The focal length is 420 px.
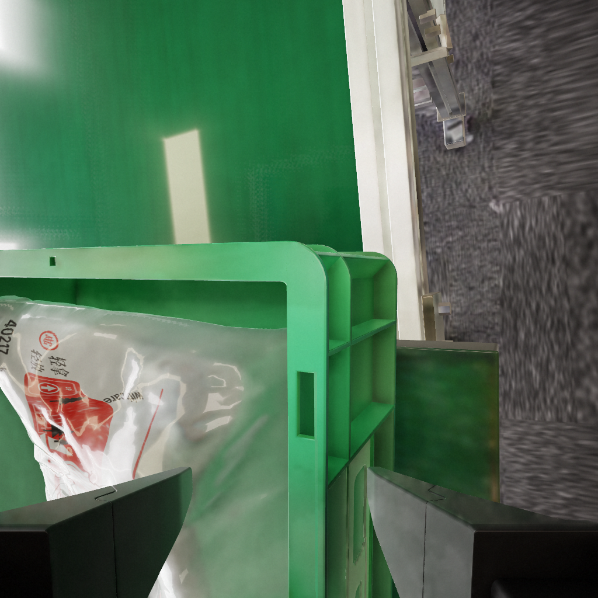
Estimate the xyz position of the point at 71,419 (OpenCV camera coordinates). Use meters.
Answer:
(-0.133, 0.070, 0.249)

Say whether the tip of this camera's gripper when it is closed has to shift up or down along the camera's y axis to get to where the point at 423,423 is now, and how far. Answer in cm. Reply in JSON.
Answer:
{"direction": "down", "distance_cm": 2.1}

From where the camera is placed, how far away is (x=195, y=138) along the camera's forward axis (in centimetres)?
45.9

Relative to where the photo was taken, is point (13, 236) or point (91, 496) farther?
point (13, 236)

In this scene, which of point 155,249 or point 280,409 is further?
point 280,409

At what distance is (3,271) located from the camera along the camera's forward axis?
23.1 centimetres

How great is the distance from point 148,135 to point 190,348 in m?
0.361

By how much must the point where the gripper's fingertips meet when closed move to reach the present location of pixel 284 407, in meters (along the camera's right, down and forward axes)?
(-0.001, -0.003, 0.085)

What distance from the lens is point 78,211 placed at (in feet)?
1.807

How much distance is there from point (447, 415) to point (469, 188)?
85.8 cm

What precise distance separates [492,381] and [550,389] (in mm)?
834

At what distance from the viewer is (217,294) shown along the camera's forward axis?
30.4 centimetres

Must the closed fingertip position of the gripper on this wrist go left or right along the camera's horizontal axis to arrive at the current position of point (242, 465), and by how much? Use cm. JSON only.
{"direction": "left", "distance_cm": 2.4}

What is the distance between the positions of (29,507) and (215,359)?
128 millimetres

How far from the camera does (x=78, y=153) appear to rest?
0.542m

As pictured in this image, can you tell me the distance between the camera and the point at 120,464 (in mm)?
226

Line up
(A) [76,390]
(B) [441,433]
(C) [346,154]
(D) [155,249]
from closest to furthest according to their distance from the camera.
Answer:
(D) [155,249], (A) [76,390], (B) [441,433], (C) [346,154]

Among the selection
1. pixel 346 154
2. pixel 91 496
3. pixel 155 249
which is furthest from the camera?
pixel 346 154

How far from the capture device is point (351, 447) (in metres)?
0.189

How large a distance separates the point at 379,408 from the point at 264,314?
9.8 cm

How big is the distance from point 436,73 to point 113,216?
0.596 m

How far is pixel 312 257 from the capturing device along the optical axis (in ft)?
0.492

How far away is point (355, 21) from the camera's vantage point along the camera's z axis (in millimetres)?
366

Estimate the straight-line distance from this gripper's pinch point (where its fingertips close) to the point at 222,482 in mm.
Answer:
86

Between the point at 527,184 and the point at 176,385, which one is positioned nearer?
the point at 176,385

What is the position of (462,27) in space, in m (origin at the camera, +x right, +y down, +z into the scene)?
(0.382, -0.634, 0.991)

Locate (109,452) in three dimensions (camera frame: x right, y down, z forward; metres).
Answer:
(-0.105, 0.085, 0.235)
